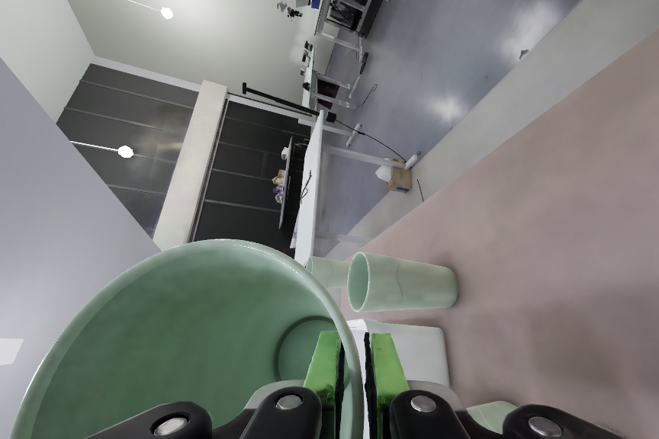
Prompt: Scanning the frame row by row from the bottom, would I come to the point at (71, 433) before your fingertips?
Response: Yes.

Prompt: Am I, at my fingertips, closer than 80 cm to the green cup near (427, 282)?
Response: Yes.

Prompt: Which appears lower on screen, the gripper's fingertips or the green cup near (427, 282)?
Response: The gripper's fingertips.

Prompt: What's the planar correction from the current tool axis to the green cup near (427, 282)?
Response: 10.7 cm right, 2.6 cm down.

